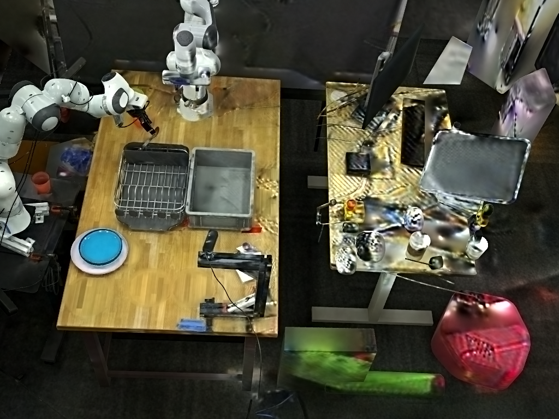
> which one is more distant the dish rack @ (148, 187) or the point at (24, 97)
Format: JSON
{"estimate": "dish rack @ (148, 187)"}
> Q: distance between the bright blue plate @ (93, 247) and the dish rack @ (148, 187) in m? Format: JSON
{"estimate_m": 0.37}
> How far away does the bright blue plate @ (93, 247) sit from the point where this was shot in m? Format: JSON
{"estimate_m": 2.99}
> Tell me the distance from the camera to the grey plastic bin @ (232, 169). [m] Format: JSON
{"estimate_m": 3.36}
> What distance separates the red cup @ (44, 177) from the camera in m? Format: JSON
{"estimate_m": 3.13}
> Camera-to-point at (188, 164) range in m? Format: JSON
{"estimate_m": 3.26}
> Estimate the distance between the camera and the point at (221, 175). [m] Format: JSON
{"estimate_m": 3.33}
